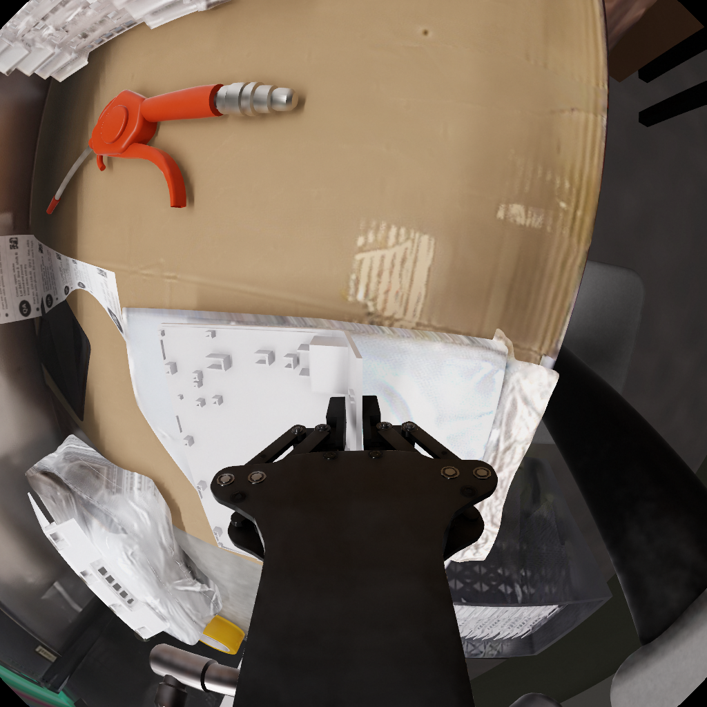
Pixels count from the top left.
> Is the white housing at (108, 587) more remote from the camera than the red air blow gun at (129, 122)? Write 1 for yes and 0 for no.
1
> How far does the camera sit from the white label strip at (46, 274)?
The white label strip at (46, 274) sits about 0.257 m away.
> depth from camera for point (552, 554)
0.632 m from the camera.
> Estimate how far from the lens point (487, 533) is.
0.241 m or so.
> Checking: how far is point (133, 156) from my camera right now?
Approximately 0.179 m.
> With point (475, 498) as zero, what's the depth of point (163, 583)?
Something like 0.217 m.
> What's the difference between how far point (389, 333) is and how far point (433, 539) is from the camera?
I'd say 0.129 m.
